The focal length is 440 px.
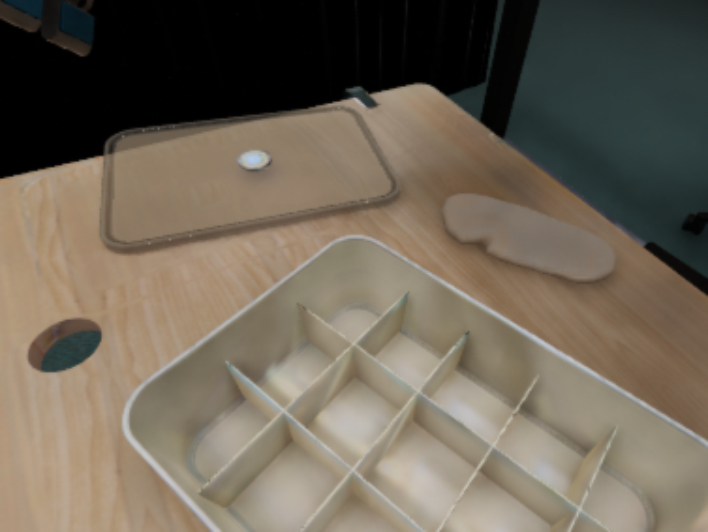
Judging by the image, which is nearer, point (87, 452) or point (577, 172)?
point (87, 452)

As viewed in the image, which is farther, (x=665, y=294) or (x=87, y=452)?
(x=665, y=294)

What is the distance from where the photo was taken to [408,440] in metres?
0.299

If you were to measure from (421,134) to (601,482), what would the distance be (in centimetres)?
45.5

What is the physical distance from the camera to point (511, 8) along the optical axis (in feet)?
4.615

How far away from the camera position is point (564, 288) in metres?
0.394

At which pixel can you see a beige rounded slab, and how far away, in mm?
(562,241), 423 mm

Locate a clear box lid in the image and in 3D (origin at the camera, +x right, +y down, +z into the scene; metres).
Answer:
(340, 155), at (-0.005, -0.129, 0.538)

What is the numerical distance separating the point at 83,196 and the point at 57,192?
2.8 cm

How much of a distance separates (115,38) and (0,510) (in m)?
1.262

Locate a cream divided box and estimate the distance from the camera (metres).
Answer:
(453, 529), 0.259 metres

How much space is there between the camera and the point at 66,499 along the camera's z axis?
0.970 ft

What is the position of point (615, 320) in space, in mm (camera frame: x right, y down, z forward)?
(244, 51, 366)

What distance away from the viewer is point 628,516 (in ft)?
0.833

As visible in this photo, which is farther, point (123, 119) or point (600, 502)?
point (123, 119)

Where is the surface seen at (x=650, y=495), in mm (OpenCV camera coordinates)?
(201, 154, 255)

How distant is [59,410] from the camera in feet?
1.109

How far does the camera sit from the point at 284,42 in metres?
1.503

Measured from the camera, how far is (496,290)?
0.396 meters

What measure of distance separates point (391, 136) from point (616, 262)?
1.043ft
